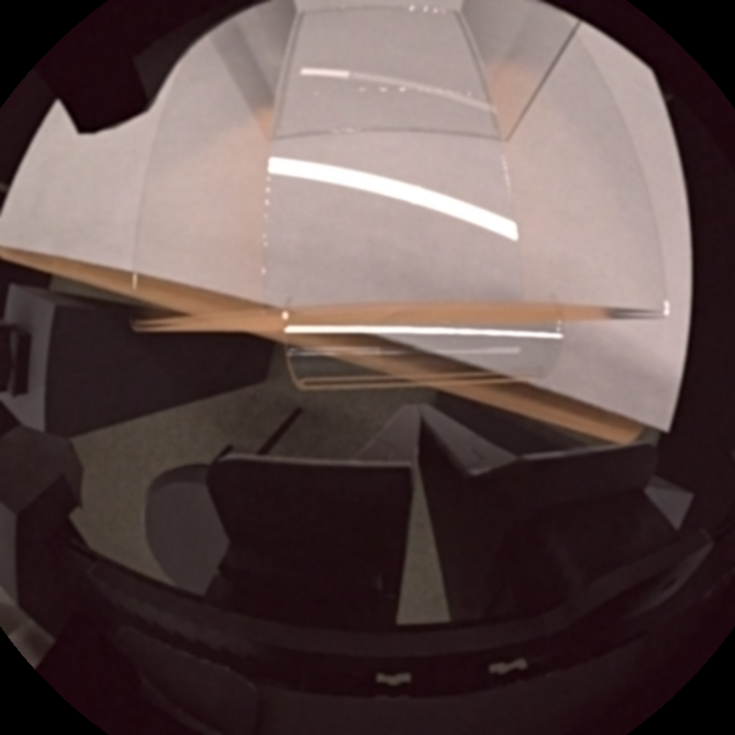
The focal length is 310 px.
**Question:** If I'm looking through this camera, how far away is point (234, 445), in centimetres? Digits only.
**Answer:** 87.9

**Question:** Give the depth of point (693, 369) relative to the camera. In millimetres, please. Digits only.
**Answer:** 678

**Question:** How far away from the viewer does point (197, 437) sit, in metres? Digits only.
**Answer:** 0.883

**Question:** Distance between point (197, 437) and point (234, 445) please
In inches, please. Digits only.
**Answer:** 5.5

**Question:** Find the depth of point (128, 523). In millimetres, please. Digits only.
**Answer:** 921

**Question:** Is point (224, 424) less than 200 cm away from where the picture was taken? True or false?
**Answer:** true

